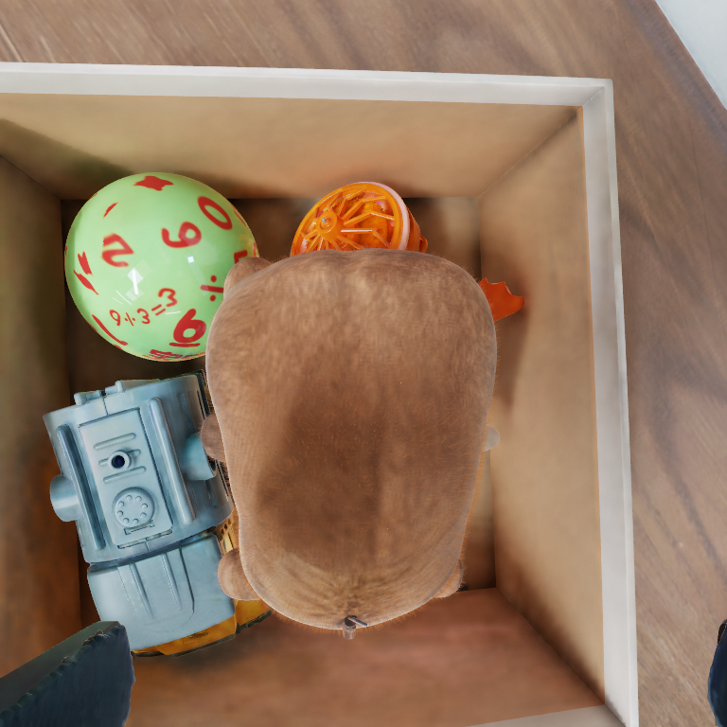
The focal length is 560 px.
lateral move to align with the surface at (504, 611): Right 5 cm
sideways alignment to the surface at (177, 487): Left 6 cm
lateral correction for the surface at (295, 48): Left
fingertips to the surface at (295, 48) along approach axis: 20 cm
